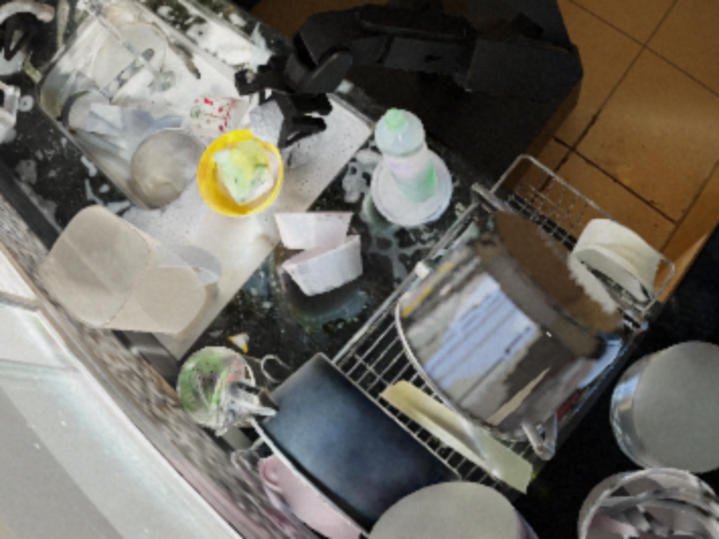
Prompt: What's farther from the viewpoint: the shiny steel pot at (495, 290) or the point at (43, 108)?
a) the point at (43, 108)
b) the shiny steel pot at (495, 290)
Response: a

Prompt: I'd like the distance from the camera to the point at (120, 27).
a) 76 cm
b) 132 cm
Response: b

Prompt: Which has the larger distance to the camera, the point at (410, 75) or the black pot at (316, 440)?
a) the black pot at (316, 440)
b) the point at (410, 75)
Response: b

